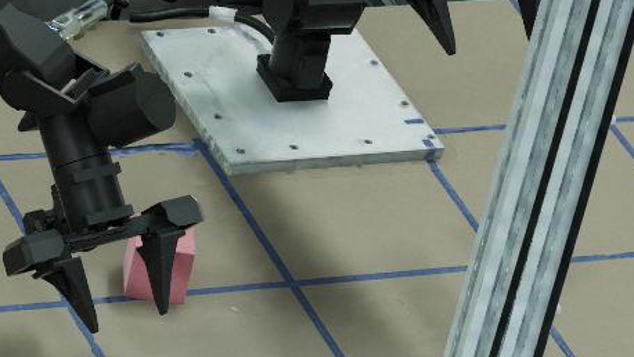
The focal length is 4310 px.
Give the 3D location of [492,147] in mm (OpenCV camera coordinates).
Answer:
(185, -33, 4561)

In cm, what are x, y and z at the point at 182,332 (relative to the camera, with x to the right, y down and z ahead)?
(-13.0, 14.9, 416.4)

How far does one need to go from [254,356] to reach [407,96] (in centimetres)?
54.8

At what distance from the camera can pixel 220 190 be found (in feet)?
14.388

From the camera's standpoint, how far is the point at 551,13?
10.525 feet

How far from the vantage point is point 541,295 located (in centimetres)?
336.1

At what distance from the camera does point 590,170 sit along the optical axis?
3293 millimetres

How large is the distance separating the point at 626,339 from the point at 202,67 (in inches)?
22.22

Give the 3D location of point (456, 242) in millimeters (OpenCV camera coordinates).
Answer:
(142, 66, 4394)

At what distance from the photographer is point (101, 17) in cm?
459.6

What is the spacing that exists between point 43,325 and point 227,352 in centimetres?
17.9

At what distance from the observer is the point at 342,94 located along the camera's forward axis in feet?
14.954

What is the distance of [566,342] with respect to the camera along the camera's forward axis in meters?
4.285

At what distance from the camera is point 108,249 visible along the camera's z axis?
13.962 feet

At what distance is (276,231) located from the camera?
14.249 feet

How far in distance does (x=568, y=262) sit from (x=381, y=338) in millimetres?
900
